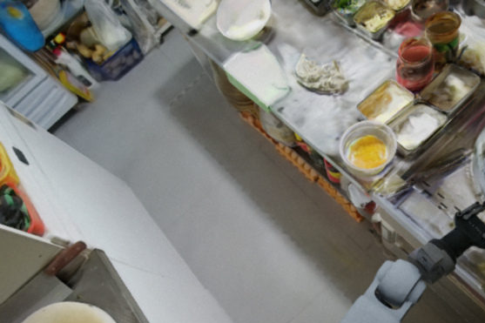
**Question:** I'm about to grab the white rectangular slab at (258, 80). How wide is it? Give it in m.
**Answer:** 0.14

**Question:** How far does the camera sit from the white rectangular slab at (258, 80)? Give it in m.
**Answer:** 1.27

